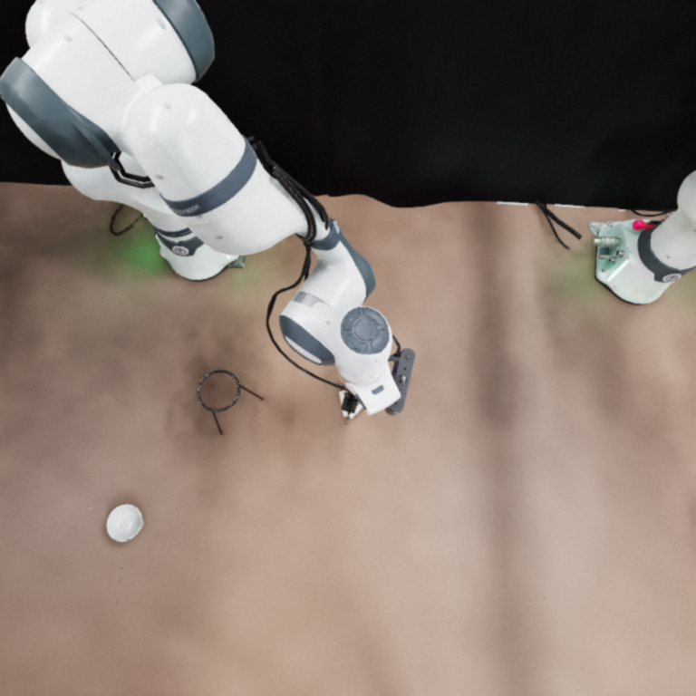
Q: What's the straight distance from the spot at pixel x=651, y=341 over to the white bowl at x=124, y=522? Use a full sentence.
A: Measured in 3D, the distance from the spot at pixel x=651, y=341 to the white bowl at x=124, y=522 is 121.2 centimetres.
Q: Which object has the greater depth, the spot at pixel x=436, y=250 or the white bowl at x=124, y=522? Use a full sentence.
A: Of the spot at pixel x=436, y=250 and the white bowl at x=124, y=522, the more remote from the camera is the spot at pixel x=436, y=250.
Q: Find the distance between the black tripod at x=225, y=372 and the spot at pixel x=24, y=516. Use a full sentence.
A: The 3D distance between the black tripod at x=225, y=372 and the spot at pixel x=24, y=516 comes to 49.6 centimetres.
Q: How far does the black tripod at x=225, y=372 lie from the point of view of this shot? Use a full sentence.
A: In this image, the depth of the black tripod at x=225, y=372 is roughly 87.1 centimetres.
